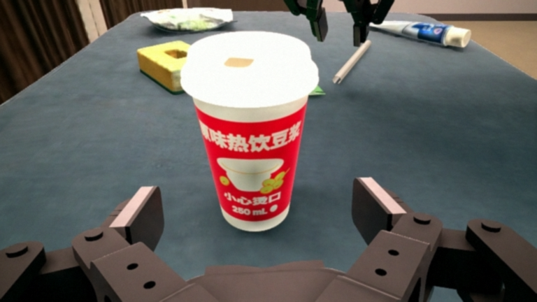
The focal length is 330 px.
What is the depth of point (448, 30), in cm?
56.0
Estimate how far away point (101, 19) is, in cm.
84.2
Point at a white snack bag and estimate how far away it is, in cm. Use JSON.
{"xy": [189, 17], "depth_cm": 63.0}
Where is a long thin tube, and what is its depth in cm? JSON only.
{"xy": [352, 63], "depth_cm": 48.4}
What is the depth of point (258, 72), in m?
0.156
